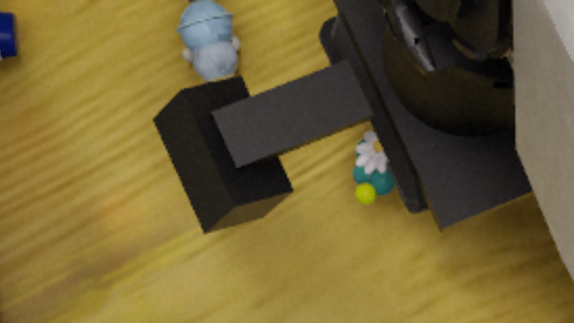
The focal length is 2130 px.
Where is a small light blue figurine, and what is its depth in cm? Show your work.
Position in the image: (218, 47)
Opposite edges: (184, 45), (232, 34)
Size in pixels = √((232 − 184)² + (45 − 34)²) = 49 px
True size ≈ 1.9 cm
Distance from the camera = focal length × true size ÷ size in pixels = 2130 × 1.9 ÷ 49 = 82.6 cm
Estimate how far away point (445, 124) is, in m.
0.698
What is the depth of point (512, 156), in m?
0.707
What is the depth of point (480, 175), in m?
0.705
